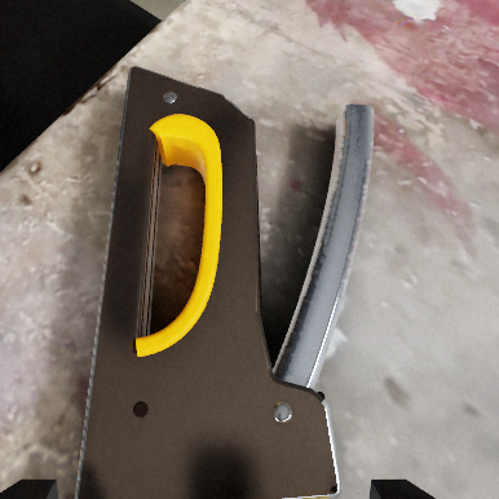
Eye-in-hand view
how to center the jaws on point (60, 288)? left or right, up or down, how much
Left by 63 mm, up by 24 mm.
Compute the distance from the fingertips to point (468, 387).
Around 96 mm.
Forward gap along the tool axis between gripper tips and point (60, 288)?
Around 48 mm.
